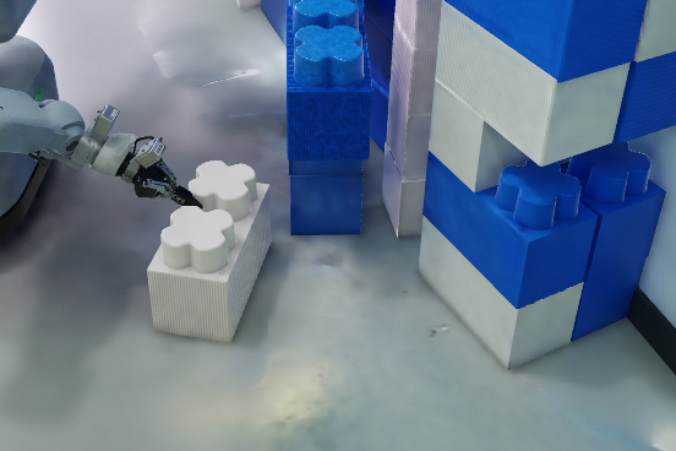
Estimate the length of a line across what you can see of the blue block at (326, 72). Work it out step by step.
Actual span ~ 14.9 cm
Opposite edges: (286, 73), (370, 72)
Span in pixels = sqrt((370 - 286)**2 + (73 - 72)**2) = 84 px
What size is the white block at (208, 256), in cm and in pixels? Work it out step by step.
Actual span ~ 34.9 cm
Opposite edges: (177, 334), (245, 164)
Span in pixels = sqrt((245 - 177)**2 + (334 - 164)**2) = 183 px
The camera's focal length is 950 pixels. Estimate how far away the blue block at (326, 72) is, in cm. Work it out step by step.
Distance = focal length * actual span / span in pixels = 950 * 14.9 / 84 = 168.5 cm
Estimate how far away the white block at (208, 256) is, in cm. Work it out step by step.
Distance = focal length * actual span / span in pixels = 950 * 34.9 / 183 = 181.2 cm
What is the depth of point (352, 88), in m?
1.638
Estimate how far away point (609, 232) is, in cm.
164.7
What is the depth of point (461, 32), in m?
1.555
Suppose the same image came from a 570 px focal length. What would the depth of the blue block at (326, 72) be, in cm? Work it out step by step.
Distance = focal length * actual span / span in pixels = 570 * 14.9 / 84 = 101.1 cm
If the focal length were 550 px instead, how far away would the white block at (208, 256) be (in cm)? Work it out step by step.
Distance = focal length * actual span / span in pixels = 550 * 34.9 / 183 = 104.9 cm
